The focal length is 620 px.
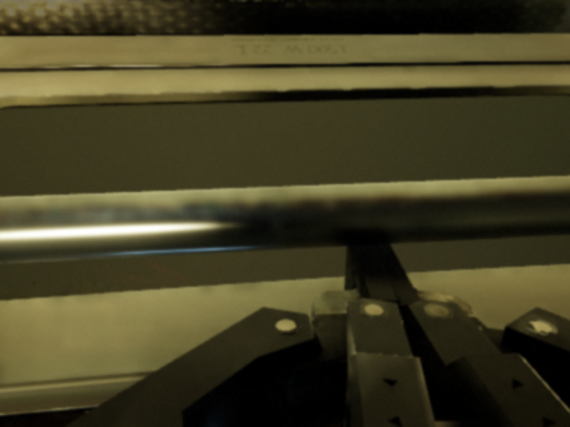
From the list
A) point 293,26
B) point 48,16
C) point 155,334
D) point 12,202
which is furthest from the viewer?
point 293,26

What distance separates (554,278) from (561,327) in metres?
0.083

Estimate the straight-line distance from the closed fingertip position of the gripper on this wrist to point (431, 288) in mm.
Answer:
30

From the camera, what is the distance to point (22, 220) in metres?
0.139

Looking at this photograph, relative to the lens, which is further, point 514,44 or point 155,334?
point 514,44

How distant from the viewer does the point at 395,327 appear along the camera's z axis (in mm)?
118

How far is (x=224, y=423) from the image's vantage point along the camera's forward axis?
0.337ft

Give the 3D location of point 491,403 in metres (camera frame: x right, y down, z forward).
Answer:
(0.030, 0.028, 0.091)

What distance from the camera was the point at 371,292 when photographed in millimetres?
136

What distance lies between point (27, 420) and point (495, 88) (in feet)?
0.842

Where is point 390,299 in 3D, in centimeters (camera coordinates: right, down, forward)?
(2.3, 1.8, 13.4)

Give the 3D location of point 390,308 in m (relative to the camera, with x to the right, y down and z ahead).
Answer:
(0.021, 0.019, 0.124)

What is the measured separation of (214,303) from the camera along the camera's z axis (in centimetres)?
17.9

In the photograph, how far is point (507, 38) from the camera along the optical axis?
0.353m

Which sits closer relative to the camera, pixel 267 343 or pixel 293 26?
pixel 267 343

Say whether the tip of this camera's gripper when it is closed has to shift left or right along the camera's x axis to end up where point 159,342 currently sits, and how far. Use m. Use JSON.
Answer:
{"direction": "left", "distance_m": 0.055}

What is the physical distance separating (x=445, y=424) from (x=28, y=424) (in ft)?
0.472

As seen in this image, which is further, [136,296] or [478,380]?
[136,296]

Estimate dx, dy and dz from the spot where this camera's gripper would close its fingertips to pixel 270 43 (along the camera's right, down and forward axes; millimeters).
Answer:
(-29, -106, 160)

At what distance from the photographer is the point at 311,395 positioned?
0.118m

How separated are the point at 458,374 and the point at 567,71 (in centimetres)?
28.3

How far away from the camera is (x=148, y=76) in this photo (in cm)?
30.3

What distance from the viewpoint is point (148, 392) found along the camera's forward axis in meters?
0.097

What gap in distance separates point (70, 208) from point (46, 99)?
0.162 metres

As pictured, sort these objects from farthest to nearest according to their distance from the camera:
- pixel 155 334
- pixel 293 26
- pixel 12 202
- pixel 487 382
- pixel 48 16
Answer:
pixel 293 26
pixel 48 16
pixel 155 334
pixel 12 202
pixel 487 382

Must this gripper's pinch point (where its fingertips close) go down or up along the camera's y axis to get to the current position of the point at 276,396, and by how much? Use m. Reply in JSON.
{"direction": "down", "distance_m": 0.019}

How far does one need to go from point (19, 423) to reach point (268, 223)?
110 mm
